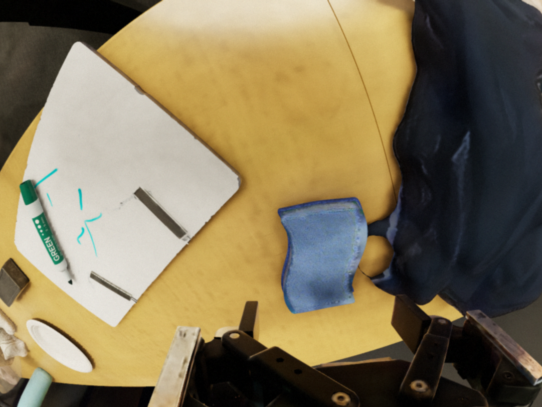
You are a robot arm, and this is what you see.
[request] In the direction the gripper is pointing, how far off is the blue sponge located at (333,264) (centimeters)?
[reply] Approximately 6.1cm
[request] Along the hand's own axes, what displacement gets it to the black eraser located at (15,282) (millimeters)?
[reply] 435mm left, 42mm down, 86mm forward
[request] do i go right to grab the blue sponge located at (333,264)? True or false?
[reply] True
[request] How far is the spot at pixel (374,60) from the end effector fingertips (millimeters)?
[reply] Approximately 179mm
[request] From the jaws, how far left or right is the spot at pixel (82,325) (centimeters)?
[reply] 35.4cm left
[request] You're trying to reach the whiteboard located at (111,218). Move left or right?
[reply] Left
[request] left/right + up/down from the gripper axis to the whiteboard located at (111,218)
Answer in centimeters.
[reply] 19.2cm left, 5.1cm up
